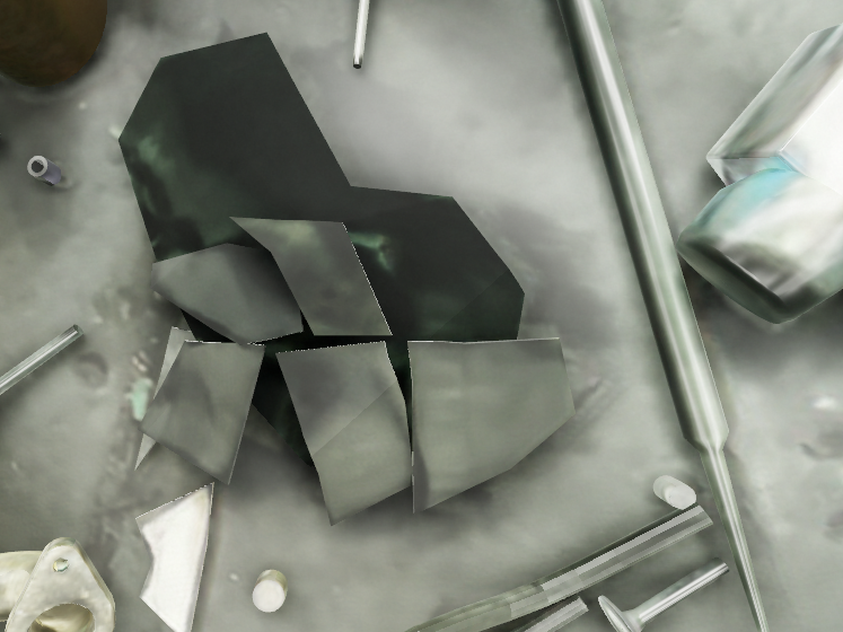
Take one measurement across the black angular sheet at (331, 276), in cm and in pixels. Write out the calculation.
Real size: about 12.6 cm
Endpoints: (150, 285), (508, 268)
Apparent size = sqrt((508 - 150)^2 + (285 - 268)^2) = 358 px
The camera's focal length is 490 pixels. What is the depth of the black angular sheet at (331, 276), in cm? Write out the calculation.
Depth = focal length * real size / apparent size = 490 * 12.6 / 358 = 17.2 cm
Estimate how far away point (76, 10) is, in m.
0.17
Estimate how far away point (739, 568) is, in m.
0.16
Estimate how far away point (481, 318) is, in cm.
16.4
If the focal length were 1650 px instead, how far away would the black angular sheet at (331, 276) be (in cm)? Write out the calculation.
Depth = focal length * real size / apparent size = 1650 * 12.6 / 358 = 58.1 cm
